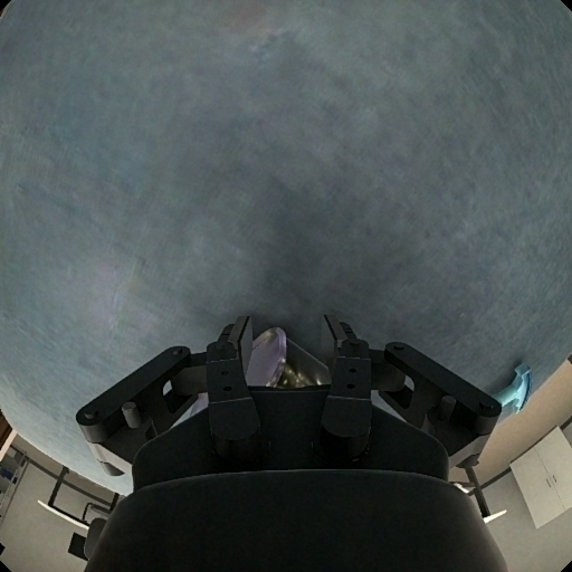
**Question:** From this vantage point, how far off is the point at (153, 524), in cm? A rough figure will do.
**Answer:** Roughly 2 centimetres.

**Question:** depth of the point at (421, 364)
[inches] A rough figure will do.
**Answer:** 4 inches from the camera.

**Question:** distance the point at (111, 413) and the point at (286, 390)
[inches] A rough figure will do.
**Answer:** roughly 2 inches

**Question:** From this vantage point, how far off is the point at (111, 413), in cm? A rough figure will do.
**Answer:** Somewhere near 6 centimetres.

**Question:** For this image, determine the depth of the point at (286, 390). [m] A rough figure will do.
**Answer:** It's 0.09 metres away.

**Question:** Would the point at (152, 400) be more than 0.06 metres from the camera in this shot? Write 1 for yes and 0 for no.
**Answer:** 1

